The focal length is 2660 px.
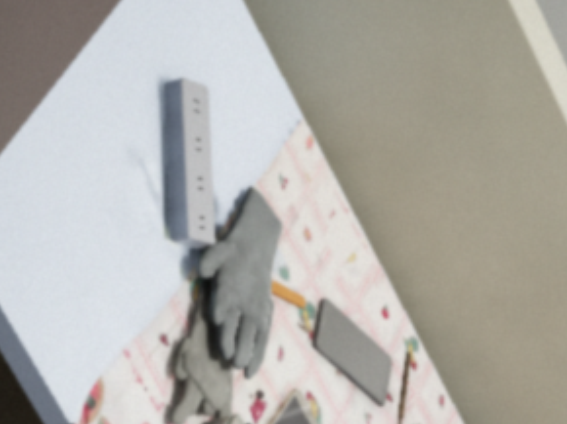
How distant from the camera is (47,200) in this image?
2846mm

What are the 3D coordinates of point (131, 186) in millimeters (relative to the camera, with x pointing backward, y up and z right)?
(-2973, 28, -169)

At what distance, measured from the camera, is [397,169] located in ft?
10.764

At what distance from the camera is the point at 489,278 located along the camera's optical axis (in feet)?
10.887

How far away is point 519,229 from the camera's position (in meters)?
3.258

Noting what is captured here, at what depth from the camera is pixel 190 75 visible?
3.107m

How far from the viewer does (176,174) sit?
3017mm

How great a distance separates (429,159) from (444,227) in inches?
3.91

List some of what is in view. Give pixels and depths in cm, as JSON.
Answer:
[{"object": "grey phone", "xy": [352, 346], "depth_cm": 325.9}, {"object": "power strip", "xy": [192, 227], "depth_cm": 300.0}]

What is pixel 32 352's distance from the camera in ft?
9.107

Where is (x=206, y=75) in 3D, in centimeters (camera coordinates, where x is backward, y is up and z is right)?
(-313.3, 16.1, -9.1)

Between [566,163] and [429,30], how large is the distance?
22.9 centimetres

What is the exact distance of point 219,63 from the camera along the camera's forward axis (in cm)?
316.1
